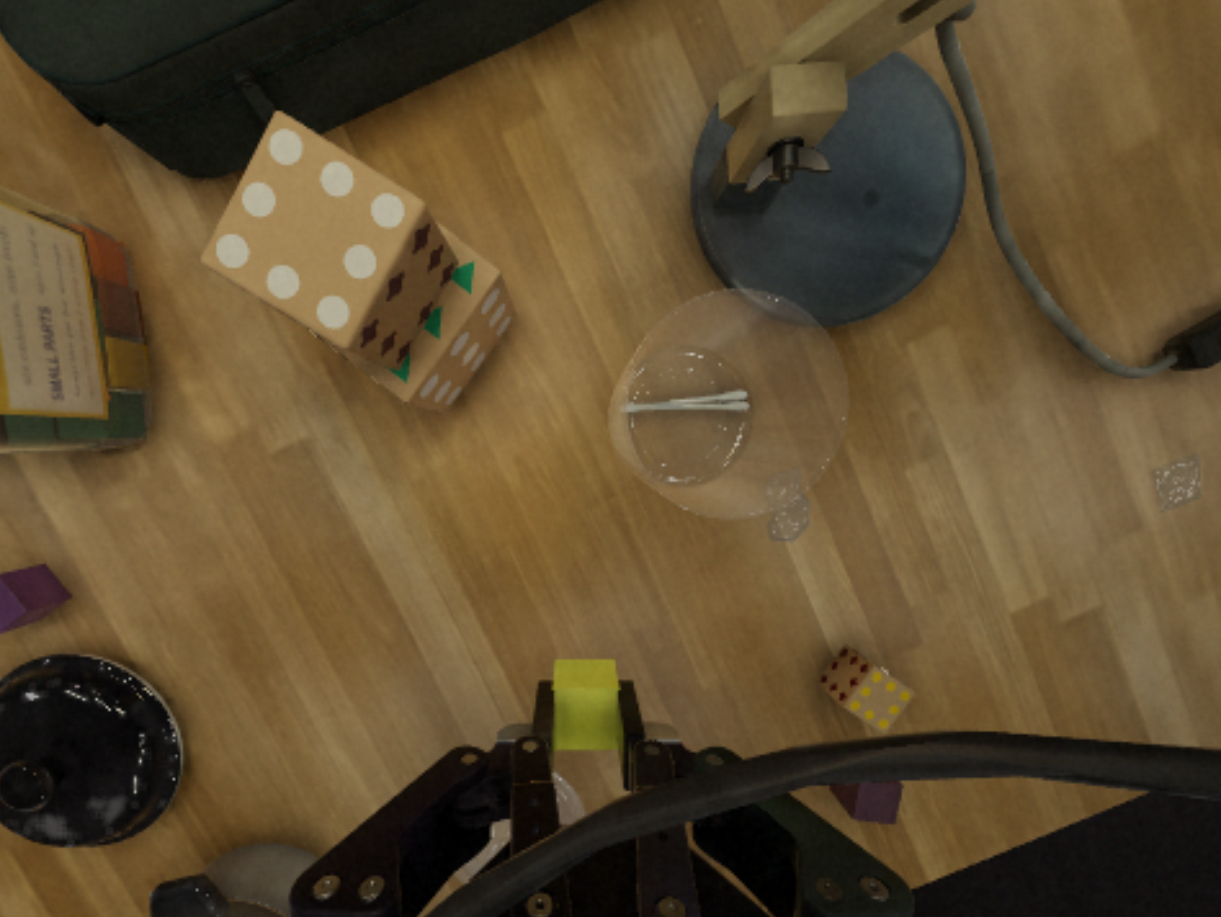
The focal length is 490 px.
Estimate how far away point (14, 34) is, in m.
0.196
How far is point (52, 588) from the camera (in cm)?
28.6
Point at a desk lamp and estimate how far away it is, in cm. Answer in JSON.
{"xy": [835, 191], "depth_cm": 26.2}
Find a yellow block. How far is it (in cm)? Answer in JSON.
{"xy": [598, 701], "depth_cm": 18.9}
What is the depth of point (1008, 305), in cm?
27.9
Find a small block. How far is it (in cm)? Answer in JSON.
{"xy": [856, 678], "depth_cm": 27.5}
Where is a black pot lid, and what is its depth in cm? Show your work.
Location: (45, 781)
Edges: (74, 654), (74, 846)
Size in the image = 846 − 654 = 192 px
Real size ≈ 11.2 cm
Distance = focal length × real size / size in the image = 490 × 11.2 / 192 = 28.6 cm
